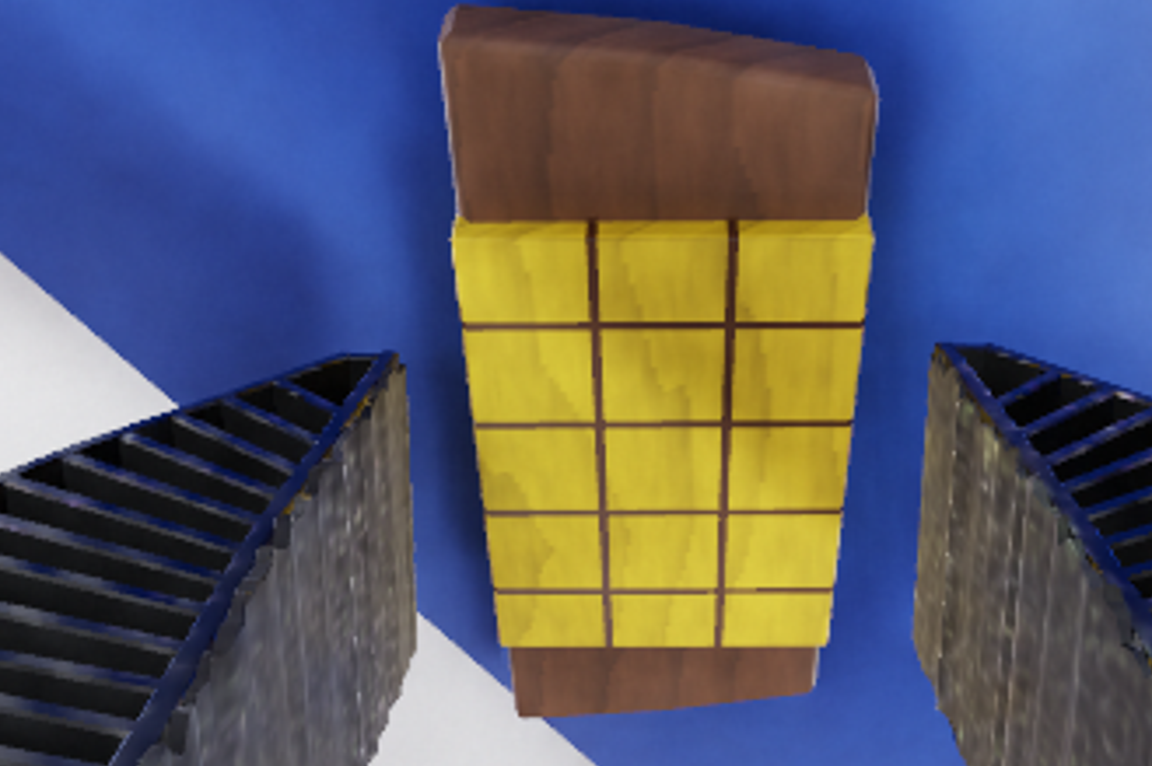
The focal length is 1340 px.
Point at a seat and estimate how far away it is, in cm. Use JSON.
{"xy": [656, 236], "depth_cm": 9.5}
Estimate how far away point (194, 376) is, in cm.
11.6
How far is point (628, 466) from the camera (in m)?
0.108
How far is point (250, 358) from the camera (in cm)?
11.4
